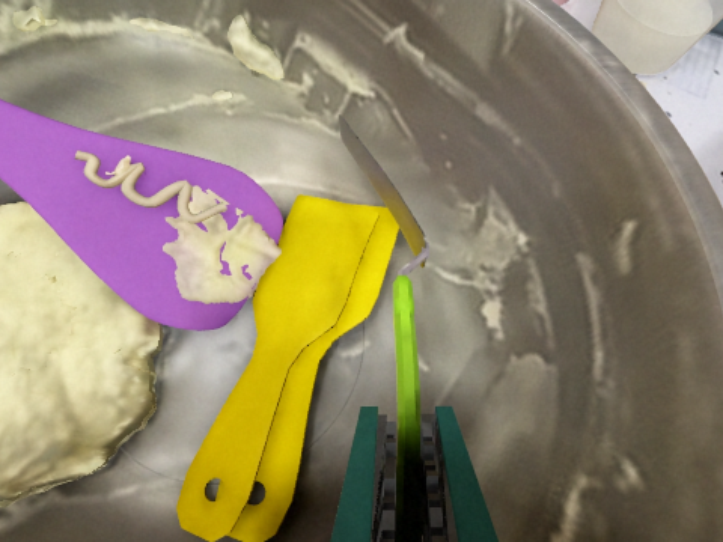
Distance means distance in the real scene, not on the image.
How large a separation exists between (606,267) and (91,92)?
261mm

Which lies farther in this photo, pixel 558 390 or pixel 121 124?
pixel 121 124

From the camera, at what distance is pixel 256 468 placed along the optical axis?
0.186m

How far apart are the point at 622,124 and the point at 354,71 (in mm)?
139

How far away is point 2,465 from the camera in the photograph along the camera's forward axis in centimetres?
16.5

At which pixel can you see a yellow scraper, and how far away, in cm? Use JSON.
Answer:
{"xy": [320, 292], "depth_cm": 21.6}

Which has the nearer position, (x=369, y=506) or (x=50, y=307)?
(x=369, y=506)

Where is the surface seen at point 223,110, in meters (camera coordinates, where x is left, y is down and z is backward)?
(0.081, -0.095, -0.245)

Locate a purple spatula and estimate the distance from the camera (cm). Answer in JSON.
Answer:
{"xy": [91, 187], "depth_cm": 18.6}

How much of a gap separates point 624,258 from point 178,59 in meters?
0.238

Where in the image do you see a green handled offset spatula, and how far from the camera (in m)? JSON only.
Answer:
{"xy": [383, 185], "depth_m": 0.169}

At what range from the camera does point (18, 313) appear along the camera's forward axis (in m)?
0.192

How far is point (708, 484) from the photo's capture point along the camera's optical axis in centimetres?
9.0

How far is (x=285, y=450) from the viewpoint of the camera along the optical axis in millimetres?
189

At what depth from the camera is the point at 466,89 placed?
0.624ft

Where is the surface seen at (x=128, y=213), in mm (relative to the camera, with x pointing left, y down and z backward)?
(107, -27, -195)

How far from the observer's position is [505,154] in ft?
0.606

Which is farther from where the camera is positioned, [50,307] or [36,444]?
[50,307]

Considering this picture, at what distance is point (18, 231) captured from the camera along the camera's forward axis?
201 mm

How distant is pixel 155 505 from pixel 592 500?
0.594 feet
